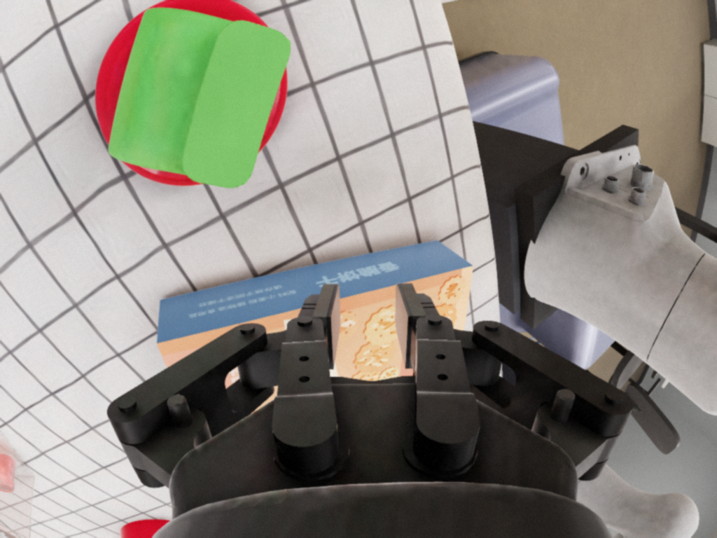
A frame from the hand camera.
The distance between the lens and the green toy block at (x=209, y=71) is 0.099 m.
The z-distance from the camera to point (x=647, y=187) is 0.258 m.
Between point (x=27, y=104) and point (x=598, y=394), the lens is nearest to point (x=598, y=394).
Measured from the camera, point (x=712, y=368) is 0.157 m away.
The vector from the green toy block at (x=209, y=71) to point (x=27, y=104) has a length of 0.126 m.
The camera's distance to point (x=89, y=395) comes out to 0.206 m.
The camera's distance to point (x=21, y=160) comes out to 0.127 m.
